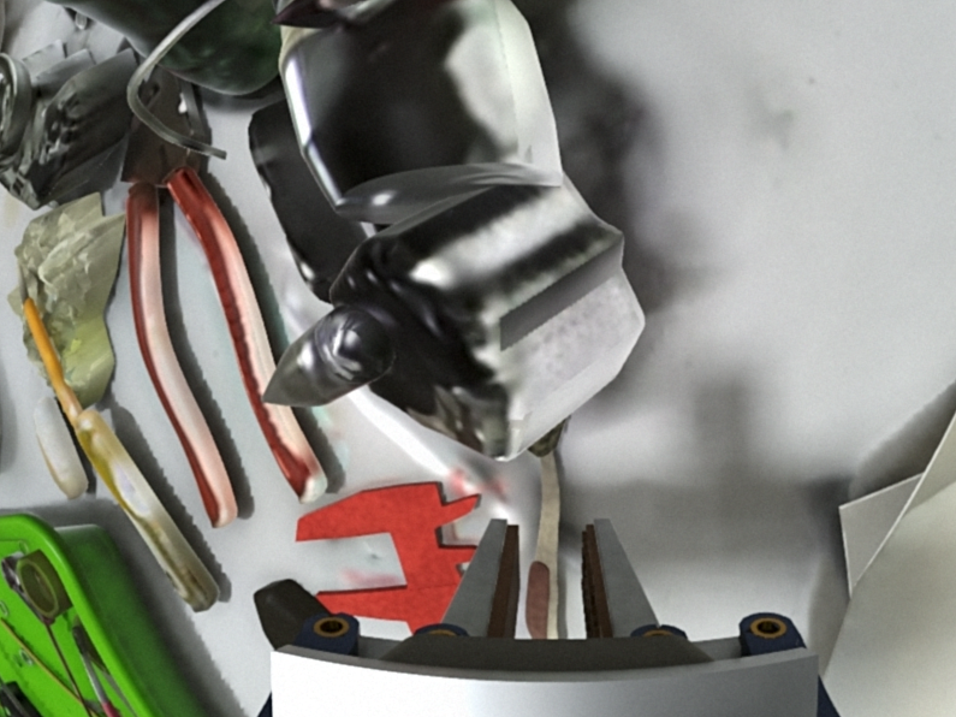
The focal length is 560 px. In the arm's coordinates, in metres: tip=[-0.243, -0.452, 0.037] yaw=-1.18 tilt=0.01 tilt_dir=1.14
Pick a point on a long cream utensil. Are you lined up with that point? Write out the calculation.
Long cream utensil: at (542, 604)
Spot straight below the gripper: (551, 507)
Gap right in the picture: about -0.003 m
Gap up in the picture: about -0.036 m
Picture right, in the arm's axes = (cos(yaw), sin(yaw)) = (cos(-1.18), sin(-1.18)) = (0.381, -0.925)
Picture up, in the arm's axes = (-sin(yaw), cos(yaw)) = (0.925, 0.381)
Move = gap right * picture right + gap up * picture up = -0.003 * (0.381, -0.925) + (-0.036) * (0.925, 0.381) = (-0.034, -0.011) m
Goal = tip + move = (-0.243, -0.452) + (-0.034, -0.011) = (-0.277, -0.463) m
Length of the move = sqrt((-0.034)^2 + (-0.011)^2) = 0.036 m
Lined up (within 0.02 m)? 0.036 >= 0.02, so no
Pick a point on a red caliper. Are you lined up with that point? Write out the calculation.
Red caliper: at (378, 508)
Spot straight below the gripper: (551, 507)
Gap right in the picture: about -0.059 m
Gap up in the picture: about -0.005 m
Picture right, in the arm's axes = (cos(yaw), sin(yaw)) = (cos(-1.18), sin(-1.18)) = (0.381, -0.925)
Picture up, in the arm's axes = (-sin(yaw), cos(yaw)) = (0.925, 0.381)
Move = gap right * picture right + gap up * picture up = -0.059 * (0.381, -0.925) + (-0.005) * (0.925, 0.381) = (-0.027, 0.053) m
Goal = tip + move = (-0.243, -0.452) + (-0.027, 0.053) = (-0.270, -0.399) m
Length of the move = sqrt((-0.027)^2 + 0.053^2) = 0.059 m
Lined up (within 0.02 m)? 0.059 >= 0.02, so no
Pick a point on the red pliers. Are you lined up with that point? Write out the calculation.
Red pliers: at (297, 464)
Spot straight below the gripper: (551, 507)
Gap right in the picture: about -0.083 m
Gap up in the picture: about 0.012 m
Picture right, in the arm's axes = (cos(yaw), sin(yaw)) = (cos(-1.18), sin(-1.18)) = (0.381, -0.925)
Picture up, in the arm's axes = (-sin(yaw), cos(yaw)) = (0.925, 0.381)
Move = gap right * picture right + gap up * picture up = -0.083 * (0.381, -0.925) + 0.012 * (0.925, 0.381) = (-0.021, 0.081) m
Goal = tip + move = (-0.243, -0.452) + (-0.021, 0.081) = (-0.264, -0.371) m
Length of the move = sqrt((-0.021)^2 + 0.081^2) = 0.084 m
Lined up (within 0.02 m)? 0.084 >= 0.02, so no
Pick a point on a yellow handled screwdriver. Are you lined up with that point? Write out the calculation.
Yellow handled screwdriver: at (118, 484)
Spot straight below the gripper: (551, 507)
Gap right in the picture: about -0.164 m
Gap up in the picture: about -0.005 m (measured in the arm's xy plane; from this camera angle, the point appears above the landing spot)
Picture right, in the arm's axes = (cos(yaw), sin(yaw)) = (cos(-1.18), sin(-1.18)) = (0.381, -0.925)
Picture up, in the arm's axes = (-sin(yaw), cos(yaw)) = (0.925, 0.381)
Move = gap right * picture right + gap up * picture up = -0.164 * (0.381, -0.925) + (-0.005) * (0.925, 0.381) = (-0.067, 0.150) m
Goal = tip + move = (-0.243, -0.452) + (-0.067, 0.150) = (-0.310, -0.302) m
Length of the move = sqrt((-0.067)^2 + 0.150^2) = 0.164 m
Lined up (within 0.02 m)? 0.164 >= 0.02, so no
